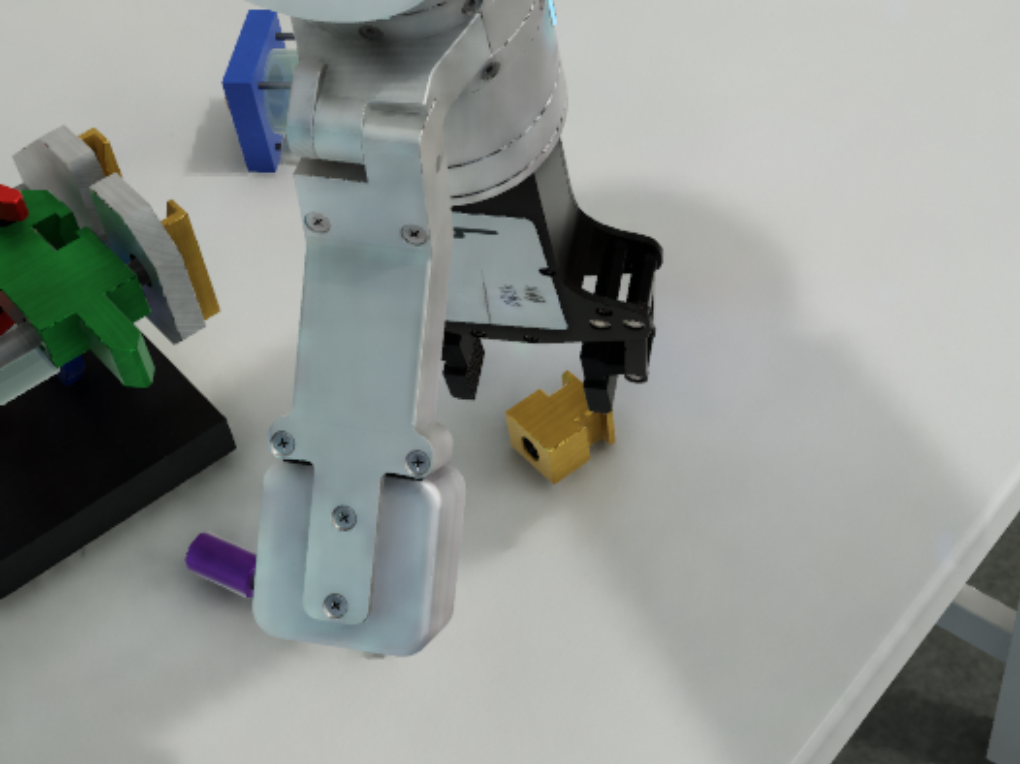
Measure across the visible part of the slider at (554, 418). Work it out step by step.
Actual size ≈ 2.9 cm
Edges: (535, 391), (585, 462)
Size in the image = √((585 - 535)² + (462 - 391)²) = 87 px
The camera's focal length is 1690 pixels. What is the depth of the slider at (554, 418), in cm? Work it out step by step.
Depth = focal length · actual size / size in the image = 1690 · 2.9 / 87 = 56.3 cm
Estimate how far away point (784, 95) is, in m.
0.696
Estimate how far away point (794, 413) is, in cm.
58.4
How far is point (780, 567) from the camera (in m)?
0.543
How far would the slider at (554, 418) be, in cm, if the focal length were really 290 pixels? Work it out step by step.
Depth = focal length · actual size / size in the image = 290 · 2.9 / 87 = 9.7 cm
